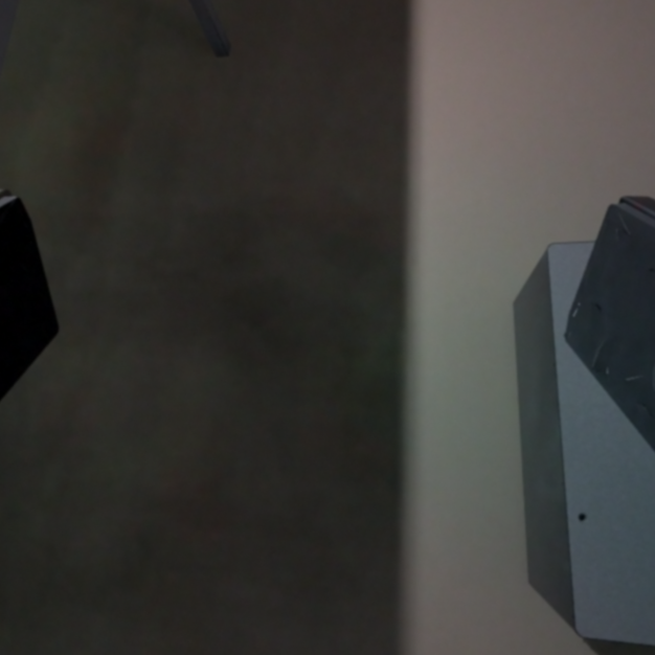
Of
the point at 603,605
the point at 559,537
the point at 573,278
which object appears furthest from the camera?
the point at 573,278

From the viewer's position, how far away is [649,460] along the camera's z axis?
2.230ft

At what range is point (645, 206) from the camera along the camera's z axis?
0.07m

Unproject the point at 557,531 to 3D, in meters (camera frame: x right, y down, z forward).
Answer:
(0.326, 0.291, 0.718)

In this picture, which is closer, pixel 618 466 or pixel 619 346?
pixel 619 346

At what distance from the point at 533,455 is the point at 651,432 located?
87.7 centimetres

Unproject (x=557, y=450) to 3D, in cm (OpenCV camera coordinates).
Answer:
(32.5, 17.5, 71.9)

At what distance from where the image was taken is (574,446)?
2.290 ft

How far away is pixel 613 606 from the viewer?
64.2 cm

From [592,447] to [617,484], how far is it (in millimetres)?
55

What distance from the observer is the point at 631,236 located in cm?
7.0

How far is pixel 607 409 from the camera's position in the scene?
70.4 centimetres

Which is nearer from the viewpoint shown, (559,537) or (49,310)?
(49,310)

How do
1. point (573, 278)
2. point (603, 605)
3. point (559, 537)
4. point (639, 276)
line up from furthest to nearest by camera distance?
point (573, 278) > point (559, 537) > point (603, 605) > point (639, 276)

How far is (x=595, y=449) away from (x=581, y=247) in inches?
11.66

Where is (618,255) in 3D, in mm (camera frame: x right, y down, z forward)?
(41, -10, 73)

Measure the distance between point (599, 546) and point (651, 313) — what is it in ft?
2.40

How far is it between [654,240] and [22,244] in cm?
8.8

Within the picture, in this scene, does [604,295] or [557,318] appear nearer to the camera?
[604,295]

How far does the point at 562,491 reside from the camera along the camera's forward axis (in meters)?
0.69

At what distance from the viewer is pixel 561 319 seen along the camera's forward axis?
74.6cm

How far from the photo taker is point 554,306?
75.2 cm

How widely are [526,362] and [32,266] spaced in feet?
3.04
